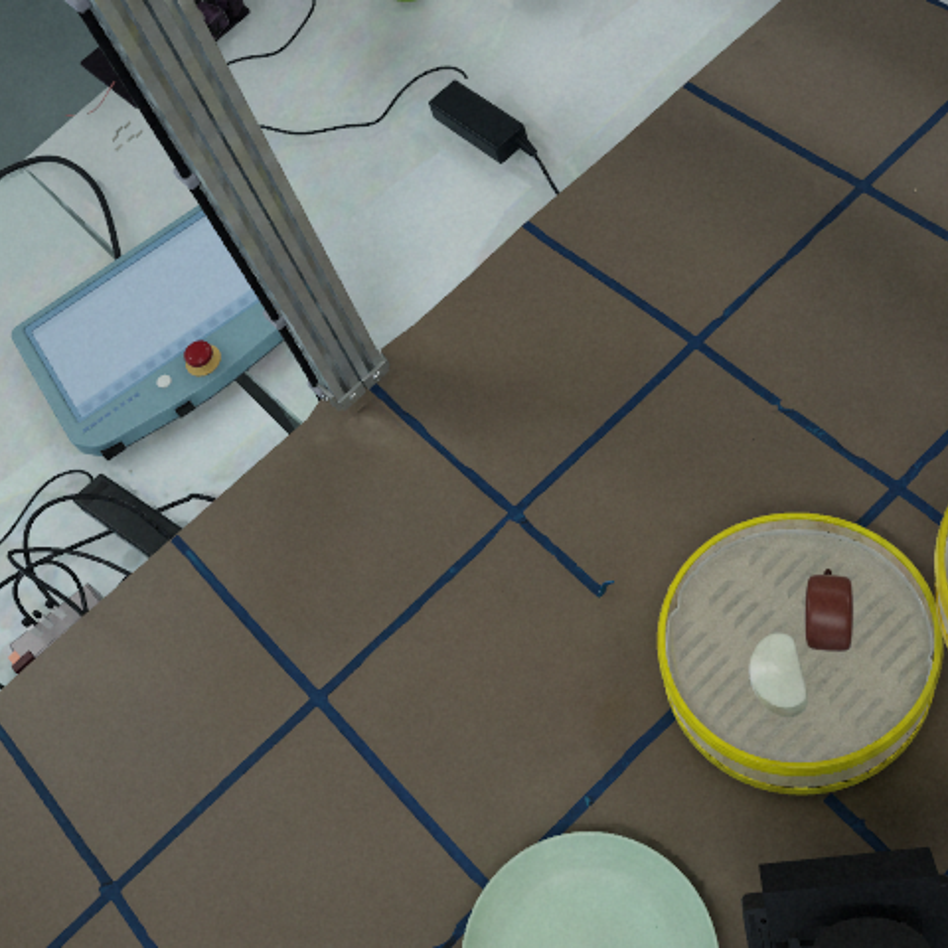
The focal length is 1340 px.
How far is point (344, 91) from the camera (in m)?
1.68
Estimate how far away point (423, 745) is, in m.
1.16
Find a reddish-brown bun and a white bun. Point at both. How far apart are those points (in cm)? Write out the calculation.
Reddish-brown bun: at (836, 591), depth ~ 106.3 cm
White bun: at (787, 698), depth ~ 103.8 cm
Offset in the image plane ~ 9.3 cm
Depth offset = 106.3 - 103.8 = 2.5 cm
Straight-line distance = sqrt(offset in the image plane**2 + depth offset**2) = sqrt(9.3**2 + 2.5**2) = 9.6 cm
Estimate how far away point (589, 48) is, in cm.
161.1
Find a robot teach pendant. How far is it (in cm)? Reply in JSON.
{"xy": [107, 348], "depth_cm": 152.2}
